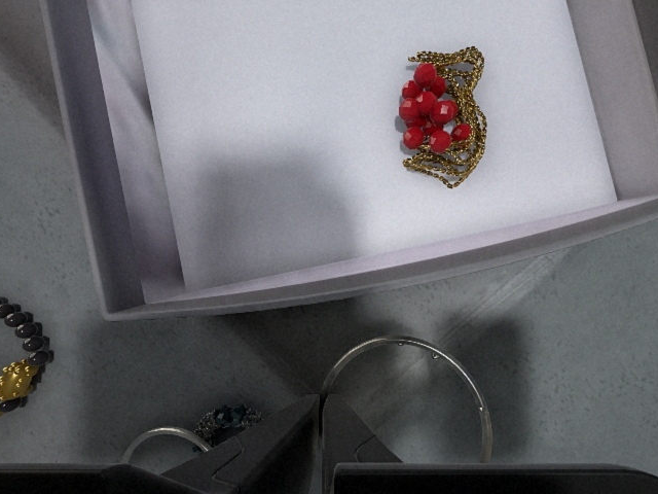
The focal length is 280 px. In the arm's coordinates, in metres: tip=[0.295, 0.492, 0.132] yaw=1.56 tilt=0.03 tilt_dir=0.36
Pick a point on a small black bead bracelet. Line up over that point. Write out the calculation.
Small black bead bracelet: pixel (25, 371)
Going straight down, the gripper lands at: (331, 369)
Offset right in the image ≈ -0.125 m
Offset up in the image ≈ 0.003 m
Image right, in the arm's axes = (cos(yaw), sin(yaw)) = (cos(1.56), sin(1.56)) = (0.011, 1.000)
Image up, in the arm's axes = (-sin(yaw), cos(yaw)) = (-1.000, 0.011)
Move = offset right · image right + offset up · image up = -0.125 · (0.011, 1.000) + 0.003 · (-1.000, 0.011) = (-0.004, -0.125) m
Target = tip + move = (0.295, 0.492) + (-0.004, -0.125) = (0.291, 0.367) m
Distance to move = √((-0.004)² + (-0.125)²) = 0.125 m
Already lined up (within 0.02 m)? 0.125 ≥ 0.02, so no
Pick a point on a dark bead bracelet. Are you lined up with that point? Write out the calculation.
Dark bead bracelet: pixel (244, 419)
Going straight down, the gripper lands at: (331, 369)
Offset right in the image ≈ -0.035 m
Offset up in the image ≈ -0.016 m
Image right, in the arm's axes = (cos(yaw), sin(yaw)) = (cos(1.56), sin(1.56)) = (0.011, 1.000)
Image up, in the arm's axes = (-sin(yaw), cos(yaw)) = (-1.000, 0.011)
Move = offset right · image right + offset up · image up = -0.035 · (0.011, 1.000) + (-0.016) · (-1.000, 0.011) = (0.016, -0.035) m
Target = tip + move = (0.295, 0.492) + (0.016, -0.035) = (0.311, 0.457) m
Distance to move = √(0.016² + (-0.035)²) = 0.038 m
Lined up (within 0.02 m)? 0.038 ≥ 0.02, so no
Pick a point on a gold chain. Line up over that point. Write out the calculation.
Gold chain: pixel (412, 105)
Going straight down, the gripper lands at: (331, 369)
Offset right in the image ≈ 0.033 m
Offset up in the image ≈ 0.108 m
Image right, in the arm's axes = (cos(yaw), sin(yaw)) = (cos(1.56), sin(1.56)) = (0.011, 1.000)
Image up, in the arm's axes = (-sin(yaw), cos(yaw)) = (-1.000, 0.011)
Move = offset right · image right + offset up · image up = 0.033 · (0.011, 1.000) + 0.108 · (-1.000, 0.011) = (-0.108, 0.034) m
Target = tip + move = (0.295, 0.492) + (-0.108, 0.034) = (0.187, 0.526) m
Distance to move = √((-0.108)² + 0.034²) = 0.113 m
Already lined up (within 0.02 m)? 0.113 ≥ 0.02, so no
